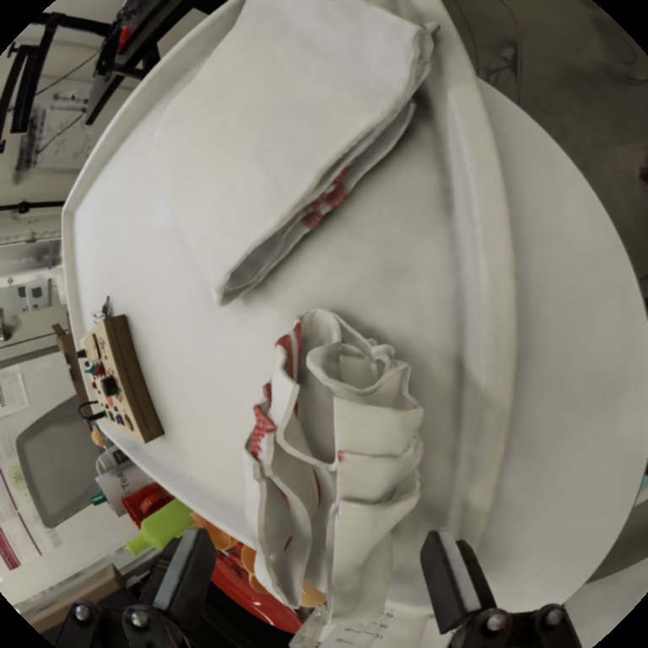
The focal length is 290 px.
- farther item, the wooden button board at (115, 356) vs the red striped crumpled towel at (299, 472): the wooden button board
- est. distance the spot at pixel (442, 245) to the spot at pixel (436, 108): 6 cm
- z offset the folded white towel at (261, 190) from the spot at pixel (342, 149): 3 cm
- the spot at pixel (436, 108) depth: 9 cm
- the spot at pixel (430, 206) depth from viewpoint: 11 cm
- nearer of the spot at pixel (368, 508) and the spot at pixel (338, 313): the spot at pixel (368, 508)
- depth at the spot at pixel (442, 245): 11 cm
